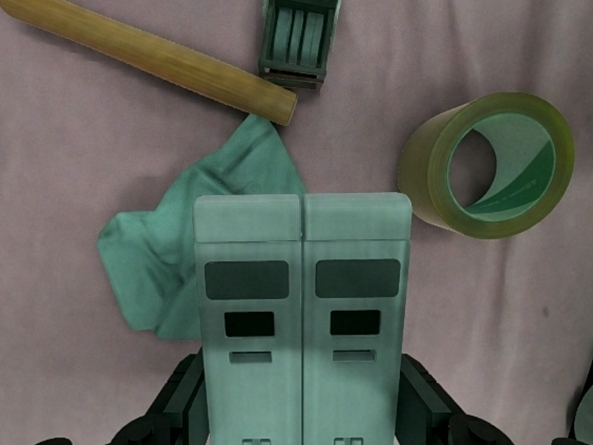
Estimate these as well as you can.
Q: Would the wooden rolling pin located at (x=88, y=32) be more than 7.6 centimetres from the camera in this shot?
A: Yes.
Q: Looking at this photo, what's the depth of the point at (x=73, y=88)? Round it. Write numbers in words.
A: Twenty centimetres.
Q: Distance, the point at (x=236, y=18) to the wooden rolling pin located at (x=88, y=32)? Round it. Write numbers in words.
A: Twelve centimetres.
